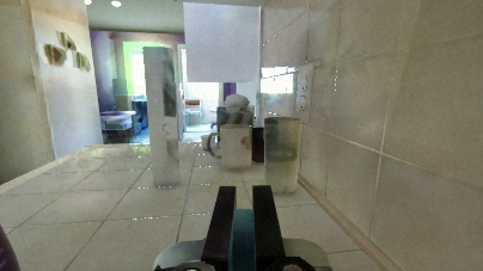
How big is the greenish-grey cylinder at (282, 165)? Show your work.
Physical size ≈ 15.0 cm
Edges: (282, 117), (282, 193)
Apparent size = 193 − 117 = 76 px
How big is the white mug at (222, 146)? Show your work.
Physical size ≈ 10.9 cm
Edges: (207, 146), (250, 146)
Apparent size = 250 − 207 = 43 px
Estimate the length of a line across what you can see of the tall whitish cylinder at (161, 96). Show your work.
Physical size ≈ 26.3 cm
Edges: (157, 46), (168, 186)
Apparent size = √((168 − 157)² + (186 − 46)²) = 140 px
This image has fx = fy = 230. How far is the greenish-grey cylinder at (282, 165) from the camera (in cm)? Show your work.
Depth = focal length × physical size ÷ apparent size = 230 × 15.0 ÷ 76 = 45.4 cm
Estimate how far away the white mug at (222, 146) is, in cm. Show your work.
Depth = focal length × physical size ÷ apparent size = 230 × 10.9 ÷ 43 = 58.3 cm
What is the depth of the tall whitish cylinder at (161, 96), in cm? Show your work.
Depth = focal length × physical size ÷ apparent size = 230 × 26.3 ÷ 140 = 43.2 cm
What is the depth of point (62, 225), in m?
0.33
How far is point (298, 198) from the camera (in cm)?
41.3
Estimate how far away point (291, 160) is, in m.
0.42
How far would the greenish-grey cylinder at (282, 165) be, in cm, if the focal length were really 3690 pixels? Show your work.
Depth = focal length × physical size ÷ apparent size = 3690 × 15.0 ÷ 76 = 728.3 cm
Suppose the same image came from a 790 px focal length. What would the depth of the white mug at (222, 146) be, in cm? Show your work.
Depth = focal length × physical size ÷ apparent size = 790 × 10.9 ÷ 43 = 200.3 cm
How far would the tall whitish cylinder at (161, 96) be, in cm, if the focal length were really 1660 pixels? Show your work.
Depth = focal length × physical size ÷ apparent size = 1660 × 26.3 ÷ 140 = 311.8 cm
